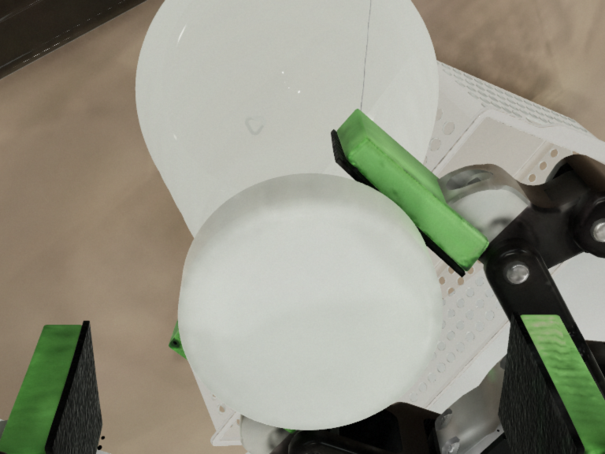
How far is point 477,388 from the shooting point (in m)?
0.227

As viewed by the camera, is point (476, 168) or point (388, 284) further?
point (476, 168)

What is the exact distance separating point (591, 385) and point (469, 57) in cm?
45.5

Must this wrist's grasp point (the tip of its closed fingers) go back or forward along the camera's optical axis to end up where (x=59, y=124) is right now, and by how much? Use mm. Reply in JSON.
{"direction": "forward", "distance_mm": 277}

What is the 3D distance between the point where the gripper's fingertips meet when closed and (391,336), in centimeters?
1.9

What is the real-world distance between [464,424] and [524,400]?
68 millimetres

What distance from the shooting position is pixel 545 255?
7.69 inches

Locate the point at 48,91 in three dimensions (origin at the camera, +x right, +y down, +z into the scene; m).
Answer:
(-0.123, -0.065, 0.433)

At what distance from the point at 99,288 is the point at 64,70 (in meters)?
0.168

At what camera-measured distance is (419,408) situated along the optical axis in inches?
9.33

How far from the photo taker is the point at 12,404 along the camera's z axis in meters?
0.592

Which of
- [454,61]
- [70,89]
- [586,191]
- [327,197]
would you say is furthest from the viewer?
[454,61]

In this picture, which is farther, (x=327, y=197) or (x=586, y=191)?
(x=586, y=191)

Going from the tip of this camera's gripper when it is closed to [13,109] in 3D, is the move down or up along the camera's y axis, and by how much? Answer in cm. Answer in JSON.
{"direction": "up", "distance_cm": 7.8}

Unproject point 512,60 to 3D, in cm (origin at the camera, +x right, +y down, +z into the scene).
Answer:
(13.7, -10.9, 59.7)

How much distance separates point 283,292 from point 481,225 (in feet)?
0.155

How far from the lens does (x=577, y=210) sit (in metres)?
0.188

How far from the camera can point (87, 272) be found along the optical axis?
53.8cm

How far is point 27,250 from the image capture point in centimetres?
50.0

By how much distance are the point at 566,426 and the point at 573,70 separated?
0.548 m

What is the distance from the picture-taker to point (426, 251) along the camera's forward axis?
0.179m

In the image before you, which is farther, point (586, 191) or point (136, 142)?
point (136, 142)

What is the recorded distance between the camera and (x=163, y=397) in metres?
0.677

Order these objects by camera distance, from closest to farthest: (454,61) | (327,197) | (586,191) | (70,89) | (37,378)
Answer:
(37,378) < (327,197) < (586,191) < (70,89) < (454,61)

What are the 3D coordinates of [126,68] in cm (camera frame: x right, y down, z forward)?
(-8.7, -7.8, 44.7)

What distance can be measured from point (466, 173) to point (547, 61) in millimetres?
447

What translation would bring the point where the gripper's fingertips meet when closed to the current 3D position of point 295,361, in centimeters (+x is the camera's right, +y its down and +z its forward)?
(-0.1, 0.5, 0.8)
